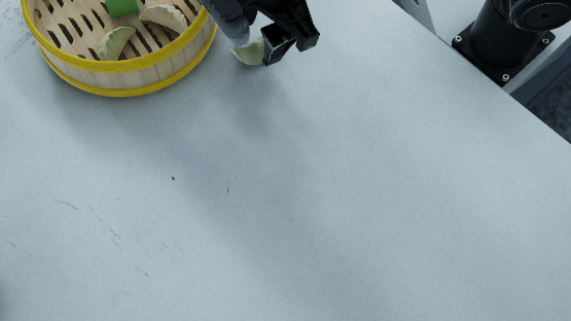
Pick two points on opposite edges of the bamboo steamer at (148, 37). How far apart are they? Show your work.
Real size ~ 19.9 cm
Opposite edges: (33, 37), (213, 37)
Size in pixels = 213 - 33 = 180 px
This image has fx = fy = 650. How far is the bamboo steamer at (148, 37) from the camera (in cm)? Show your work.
Distance from the camera = focal length * real size / size in pixels = 650 * 19.9 / 180 = 71.9 cm
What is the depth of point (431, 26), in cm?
79.3
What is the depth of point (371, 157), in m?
0.705
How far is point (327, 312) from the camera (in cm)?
64.1
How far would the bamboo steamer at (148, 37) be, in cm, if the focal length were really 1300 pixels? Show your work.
Distance from the camera = focal length * real size / size in pixels = 1300 * 19.9 / 180 = 143.7 cm
